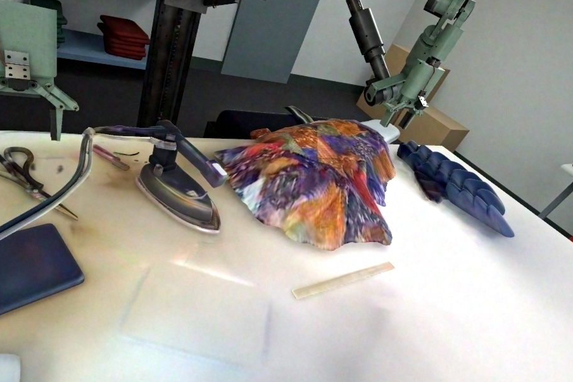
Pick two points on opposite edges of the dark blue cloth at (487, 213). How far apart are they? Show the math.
Physical size ~ 25.9 cm
Endpoints: (445, 187), (512, 229)
Size in pixels = sqrt((512 - 445)**2 + (229 - 187)**2) = 79 px
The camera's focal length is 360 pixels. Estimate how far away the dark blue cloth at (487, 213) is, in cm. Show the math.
Depth = focal length * physical size / size in pixels = 360 * 25.9 / 79 = 118.0 cm
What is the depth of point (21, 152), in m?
0.686
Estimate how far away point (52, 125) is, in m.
0.558
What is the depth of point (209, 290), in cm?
59.3
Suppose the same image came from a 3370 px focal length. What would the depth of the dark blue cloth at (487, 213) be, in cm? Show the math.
Depth = focal length * physical size / size in pixels = 3370 * 25.9 / 79 = 1104.8 cm
